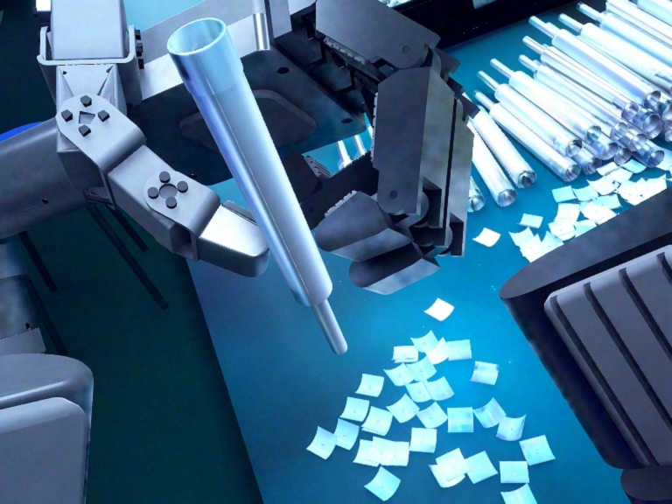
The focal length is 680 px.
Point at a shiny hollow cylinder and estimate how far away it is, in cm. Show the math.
Location: (593, 161)
Opposite edges: (578, 152), (596, 170)
Apparent size = sqrt((596 - 578)^2 + (170 - 152)^2) = 25 px
Real size: about 2.0 cm
Depth = focal length * real size / apparent size = 680 * 2.0 / 25 = 54.4 cm
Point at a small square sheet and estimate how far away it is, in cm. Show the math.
Location: (529, 448)
Opposite edges: (523, 453), (549, 446)
Apparent size = sqrt((549 - 523)^2 + (453 - 446)^2) = 27 px
Real size: about 1.4 cm
Depth = focal length * real size / apparent size = 680 * 1.4 / 27 = 35.3 cm
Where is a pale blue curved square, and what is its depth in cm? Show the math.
Location: (323, 439)
Opposite edges: (316, 454), (328, 431)
Apparent size = sqrt((328 - 316)^2 + (454 - 431)^2) = 26 px
Real size: about 1.5 cm
Depth = focal length * real size / apparent size = 680 * 1.5 / 26 = 39.2 cm
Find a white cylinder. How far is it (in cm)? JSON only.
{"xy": [642, 61], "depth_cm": 51.3}
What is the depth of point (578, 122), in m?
0.51
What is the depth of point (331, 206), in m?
0.31
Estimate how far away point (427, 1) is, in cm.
66.9
